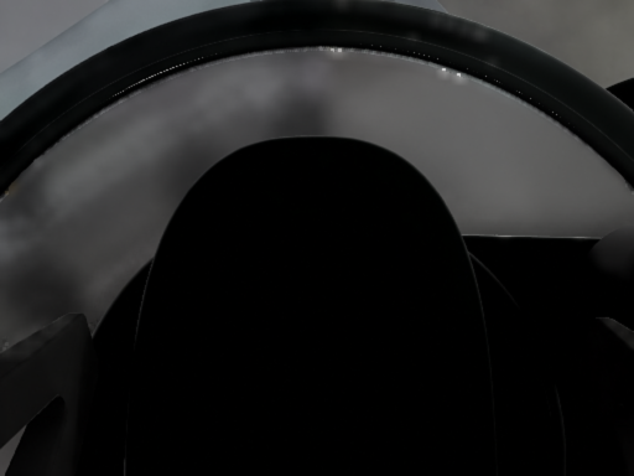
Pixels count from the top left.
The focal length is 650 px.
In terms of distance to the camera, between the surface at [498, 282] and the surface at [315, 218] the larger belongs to the surface at [498, 282].
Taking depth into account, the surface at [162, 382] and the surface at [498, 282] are 7.5 cm apart.
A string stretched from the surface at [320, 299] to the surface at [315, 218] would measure 1.4 cm.
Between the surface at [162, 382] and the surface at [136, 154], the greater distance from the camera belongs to the surface at [136, 154].
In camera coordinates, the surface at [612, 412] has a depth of 10.4 cm.
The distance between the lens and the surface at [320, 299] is 10.4 cm.
